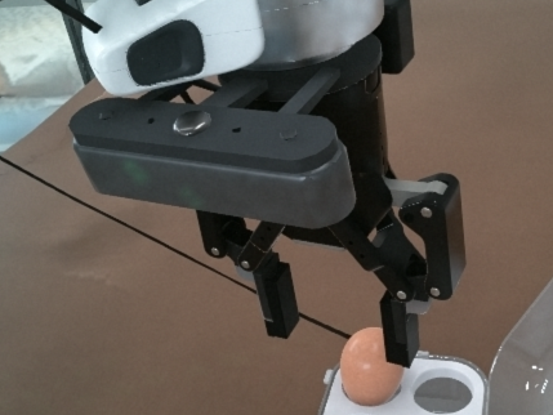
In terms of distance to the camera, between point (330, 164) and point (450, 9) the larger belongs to point (450, 9).
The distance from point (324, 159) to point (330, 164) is 0.004 m.
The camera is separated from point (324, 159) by 0.270 m.
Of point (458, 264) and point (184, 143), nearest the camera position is point (184, 143).
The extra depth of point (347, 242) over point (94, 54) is 0.082 m.
